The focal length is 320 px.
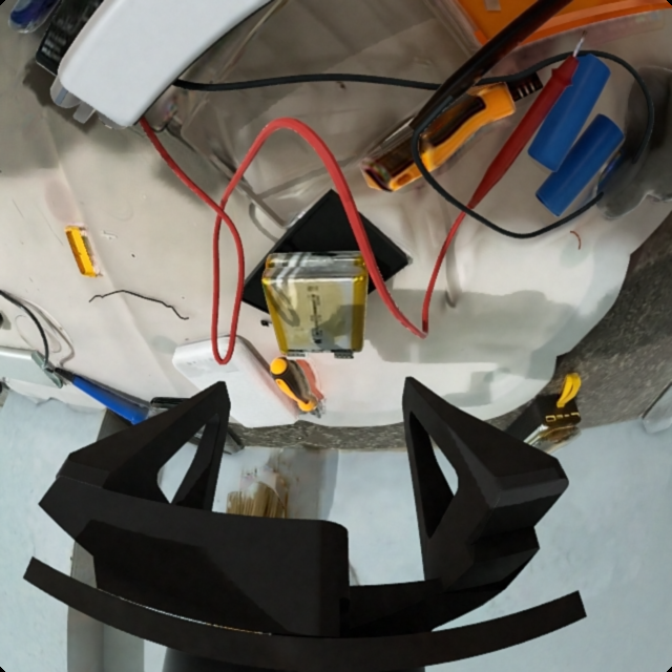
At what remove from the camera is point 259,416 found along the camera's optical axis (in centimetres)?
31.0

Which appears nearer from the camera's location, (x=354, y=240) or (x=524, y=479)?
(x=524, y=479)

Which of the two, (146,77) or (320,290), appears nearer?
(146,77)

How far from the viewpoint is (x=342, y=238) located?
0.167 m

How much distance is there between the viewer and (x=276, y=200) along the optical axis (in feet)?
0.500

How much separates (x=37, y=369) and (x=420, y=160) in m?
0.428

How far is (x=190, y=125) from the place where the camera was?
0.385ft

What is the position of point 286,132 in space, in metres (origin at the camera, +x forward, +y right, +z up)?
(0.125, -0.022, 0.091)

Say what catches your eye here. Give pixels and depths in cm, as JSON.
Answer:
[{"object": "blue battery", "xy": [563, 180], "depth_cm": 12.1}, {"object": "yellow battery pack", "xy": [313, 292], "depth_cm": 16.2}]

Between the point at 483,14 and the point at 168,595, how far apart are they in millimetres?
199

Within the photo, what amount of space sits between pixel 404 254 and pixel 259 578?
0.169 m

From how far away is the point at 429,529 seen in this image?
3.64 inches

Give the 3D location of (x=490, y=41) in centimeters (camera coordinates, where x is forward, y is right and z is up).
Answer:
(7.2, 5.5, 10.4)

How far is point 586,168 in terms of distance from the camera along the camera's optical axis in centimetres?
11.0

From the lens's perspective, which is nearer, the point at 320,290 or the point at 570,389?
the point at 320,290

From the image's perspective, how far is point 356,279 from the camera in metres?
0.156

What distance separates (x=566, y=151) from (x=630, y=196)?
49 mm

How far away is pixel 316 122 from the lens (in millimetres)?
121
